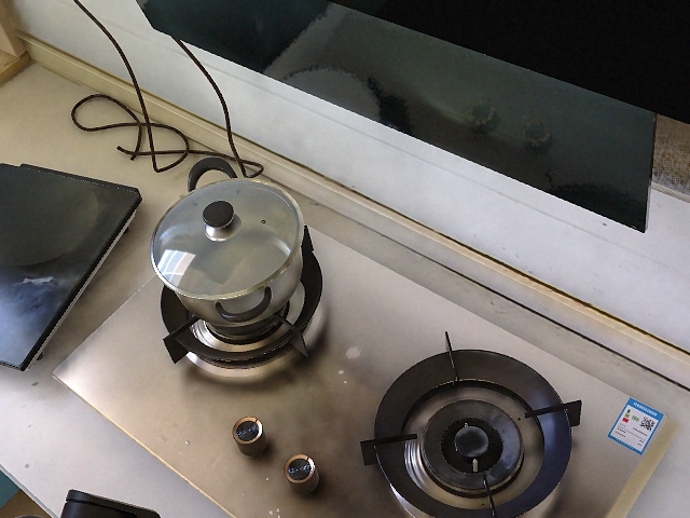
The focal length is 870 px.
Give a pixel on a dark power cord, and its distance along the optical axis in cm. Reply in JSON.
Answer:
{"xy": [240, 164], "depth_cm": 136.2}

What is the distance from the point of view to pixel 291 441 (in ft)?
3.841

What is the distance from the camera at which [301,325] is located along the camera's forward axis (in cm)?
123.9

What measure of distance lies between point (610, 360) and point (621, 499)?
203 millimetres

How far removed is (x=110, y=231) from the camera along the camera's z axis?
4.575ft

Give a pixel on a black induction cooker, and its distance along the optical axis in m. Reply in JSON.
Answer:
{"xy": [16, 229], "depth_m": 1.425}

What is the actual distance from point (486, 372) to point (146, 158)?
2.521ft

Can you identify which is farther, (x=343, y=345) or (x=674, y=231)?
(x=343, y=345)

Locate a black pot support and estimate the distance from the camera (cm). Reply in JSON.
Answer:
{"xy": [528, 385], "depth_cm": 113.8}

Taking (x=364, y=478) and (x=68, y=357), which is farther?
(x=68, y=357)

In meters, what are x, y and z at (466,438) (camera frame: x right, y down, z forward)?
(0.153, 0.226, 1.104)

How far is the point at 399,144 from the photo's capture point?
48.45 inches

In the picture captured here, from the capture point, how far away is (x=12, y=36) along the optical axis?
1.758 metres

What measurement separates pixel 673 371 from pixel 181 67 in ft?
2.990

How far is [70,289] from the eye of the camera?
4.354 feet

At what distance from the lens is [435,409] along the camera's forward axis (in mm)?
1168

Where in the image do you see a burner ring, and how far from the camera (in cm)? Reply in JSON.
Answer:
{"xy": [486, 414], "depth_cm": 113.1}

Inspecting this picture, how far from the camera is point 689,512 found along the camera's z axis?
106.0cm

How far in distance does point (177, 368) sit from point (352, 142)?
42.1 cm

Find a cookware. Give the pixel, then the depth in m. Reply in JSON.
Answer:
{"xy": [212, 230], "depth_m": 1.165}

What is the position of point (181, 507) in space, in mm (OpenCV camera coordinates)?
(-214, 326, 1143)

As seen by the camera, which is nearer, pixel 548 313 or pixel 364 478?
pixel 364 478
